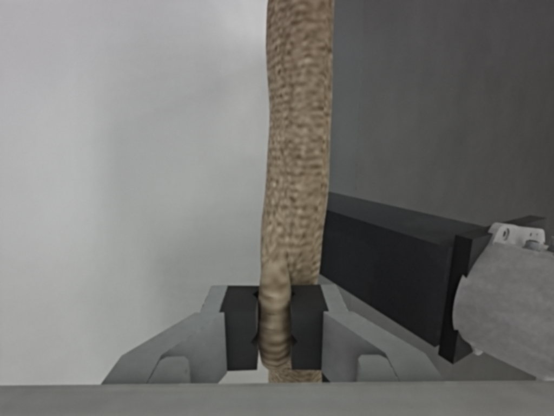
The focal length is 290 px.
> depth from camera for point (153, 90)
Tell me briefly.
Depth: 0.161 meters.
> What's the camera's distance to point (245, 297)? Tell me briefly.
0.080 meters from the camera.
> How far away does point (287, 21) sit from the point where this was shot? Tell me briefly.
Its depth is about 0.089 meters.
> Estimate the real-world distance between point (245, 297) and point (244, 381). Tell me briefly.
Roughly 0.193 meters in a straight line.
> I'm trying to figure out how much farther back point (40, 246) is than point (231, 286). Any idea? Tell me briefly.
It's 0.064 meters deeper.
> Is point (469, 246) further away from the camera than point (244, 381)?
yes
